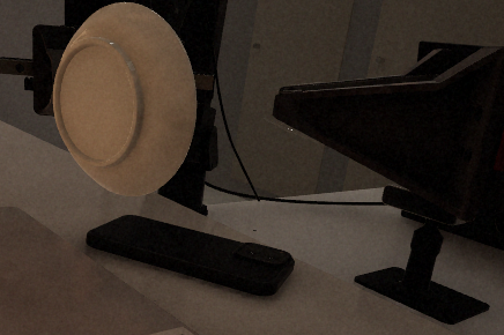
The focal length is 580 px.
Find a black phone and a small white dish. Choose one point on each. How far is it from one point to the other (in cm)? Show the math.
Black phone: pixel (180, 251), depth ≈ 45.8 cm
Small white dish: pixel (124, 89), depth ≈ 27.6 cm
Difference across the image ≈ 9.4 cm
Depth difference = 45.8 − 27.6 = 18.2 cm
Total distance = √(difference across the image² + depth difference²) = √(9.4² + 18.2²) = 20.5 cm
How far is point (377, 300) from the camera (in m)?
0.438
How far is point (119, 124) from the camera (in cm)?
28.3
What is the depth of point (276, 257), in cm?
46.4
